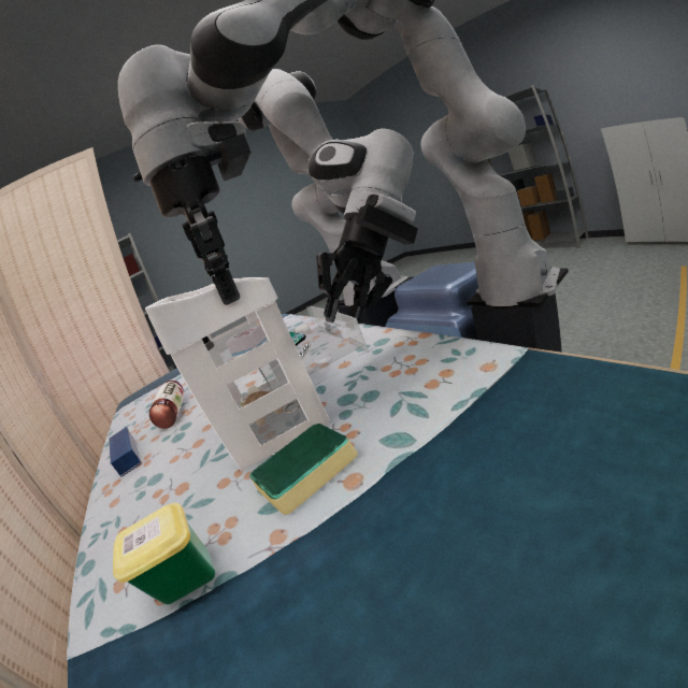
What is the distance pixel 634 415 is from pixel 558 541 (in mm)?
163

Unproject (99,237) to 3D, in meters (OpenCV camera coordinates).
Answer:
(-0.927, -0.406, 1.005)

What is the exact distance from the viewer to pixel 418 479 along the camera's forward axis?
0.312 meters

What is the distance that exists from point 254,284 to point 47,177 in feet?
4.117

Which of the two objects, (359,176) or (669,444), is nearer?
(669,444)

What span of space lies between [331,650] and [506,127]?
0.672 meters

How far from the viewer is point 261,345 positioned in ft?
1.347

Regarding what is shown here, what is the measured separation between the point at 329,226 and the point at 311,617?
921 millimetres

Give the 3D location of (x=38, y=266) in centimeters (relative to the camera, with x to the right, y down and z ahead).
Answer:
(-112.0, -28.5, 85.7)

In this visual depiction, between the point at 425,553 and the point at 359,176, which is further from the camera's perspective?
the point at 359,176

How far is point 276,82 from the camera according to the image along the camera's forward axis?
1.820 feet

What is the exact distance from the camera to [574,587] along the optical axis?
0.487 ft

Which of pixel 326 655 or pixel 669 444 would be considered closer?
pixel 326 655

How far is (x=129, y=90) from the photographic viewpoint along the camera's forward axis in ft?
0.820

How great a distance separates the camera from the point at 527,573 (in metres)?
0.177

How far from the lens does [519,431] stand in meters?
0.311

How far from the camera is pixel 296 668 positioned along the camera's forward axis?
16.4 centimetres
